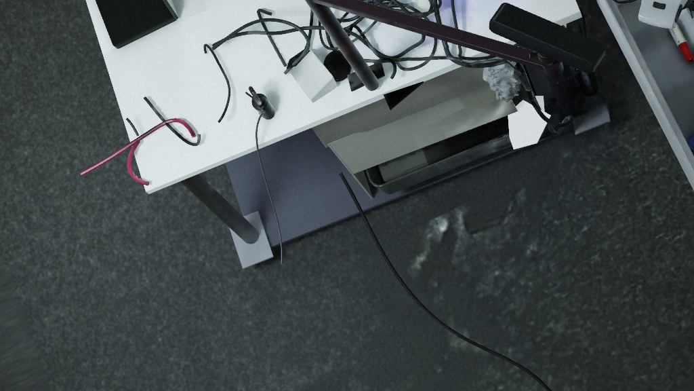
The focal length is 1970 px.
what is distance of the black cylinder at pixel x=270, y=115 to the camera 3.77 m
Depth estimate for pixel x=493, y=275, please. 4.39 m
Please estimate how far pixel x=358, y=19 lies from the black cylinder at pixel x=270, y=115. 0.25 m
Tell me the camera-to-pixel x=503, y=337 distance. 4.35 m
